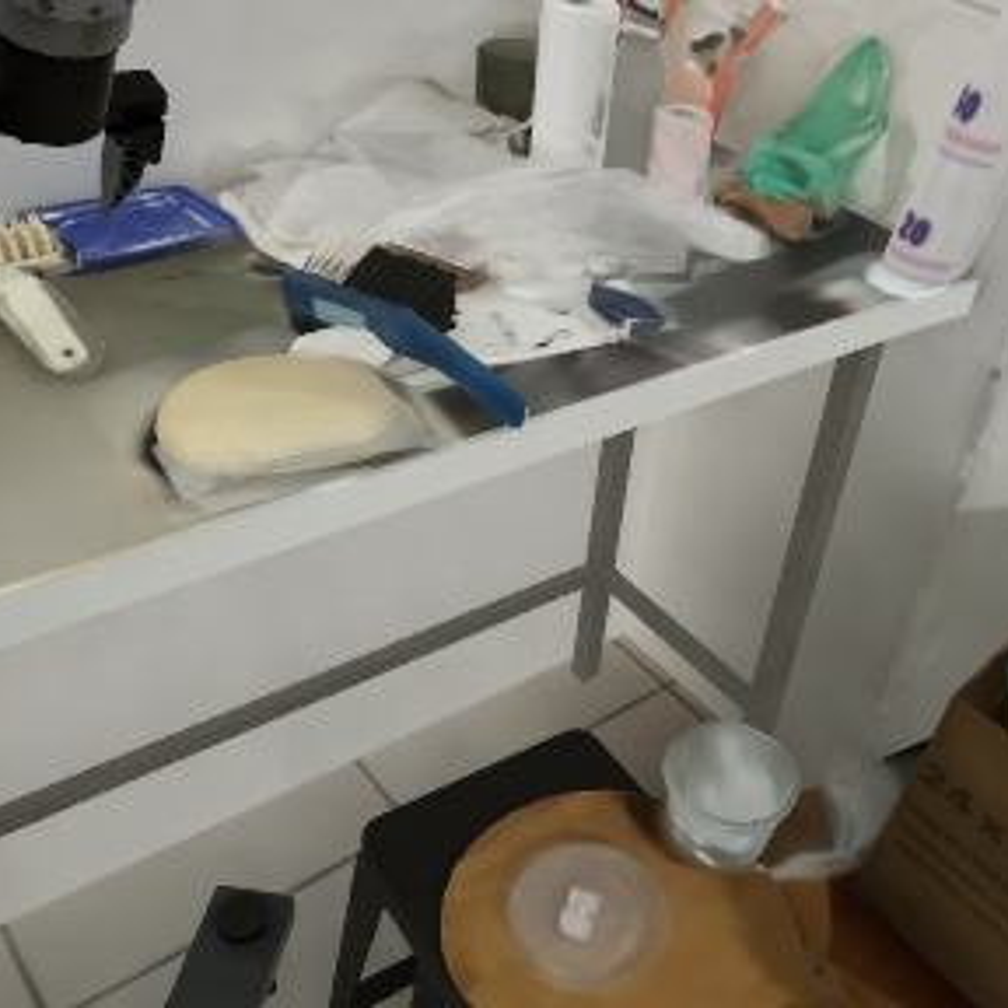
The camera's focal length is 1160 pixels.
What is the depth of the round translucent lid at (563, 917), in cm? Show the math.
Actual span ≈ 11.7 cm
Edge pixels: (508, 917), (647, 917)
Span in pixels = 647 − 508 = 139 px
Distance = focal length × actual span / span in pixels = 1160 × 11.7 / 139 = 97.6 cm
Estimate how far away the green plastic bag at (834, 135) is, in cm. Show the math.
Actual span ≈ 12.0 cm
Edge pixels: (802, 101), (881, 184)
Span in pixels = √((881 − 802)² + (184 − 101)²) = 115 px
Distance = focal length × actual span / span in pixels = 1160 × 12.0 / 115 = 121.0 cm
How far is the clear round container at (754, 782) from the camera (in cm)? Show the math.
Actual span ≈ 13.0 cm
Edge pixels: (729, 721), (729, 867)
Span in pixels = 867 − 721 = 146 px
Distance = focal length × actual span / span in pixels = 1160 × 13.0 / 146 = 103.3 cm
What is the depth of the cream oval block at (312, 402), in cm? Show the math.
Actual span ≈ 15.8 cm
Edge pixels: (157, 437), (401, 383)
Span in pixels = √((401 − 157)² + (437 − 383)²) = 250 px
Distance = focal length × actual span / span in pixels = 1160 × 15.8 / 250 = 73.3 cm
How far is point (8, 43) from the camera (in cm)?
61.1
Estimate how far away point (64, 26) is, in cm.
59.6
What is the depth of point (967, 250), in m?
1.01
